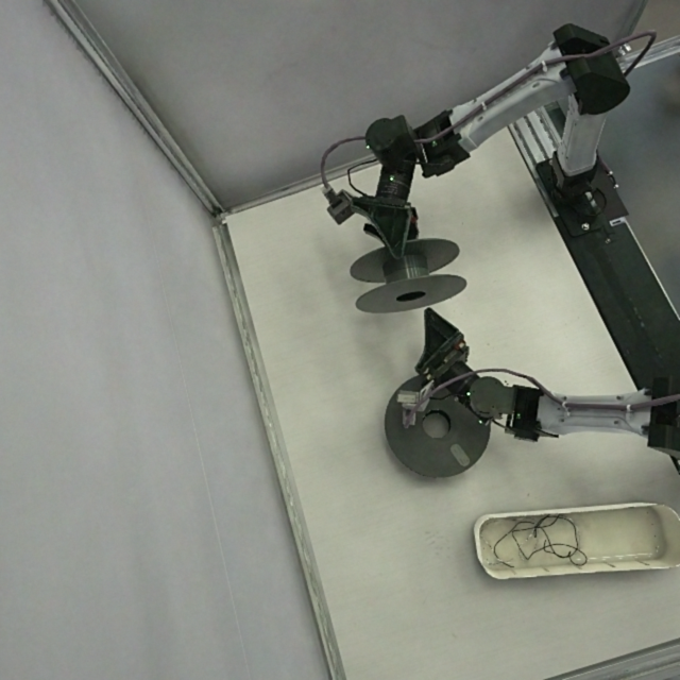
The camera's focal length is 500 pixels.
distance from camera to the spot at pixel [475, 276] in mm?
1099
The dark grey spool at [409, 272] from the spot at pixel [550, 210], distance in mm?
464
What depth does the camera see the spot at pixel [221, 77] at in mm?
932
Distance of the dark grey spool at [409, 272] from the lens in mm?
868
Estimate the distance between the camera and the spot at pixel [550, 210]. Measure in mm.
1119
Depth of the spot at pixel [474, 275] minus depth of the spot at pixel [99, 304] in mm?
513
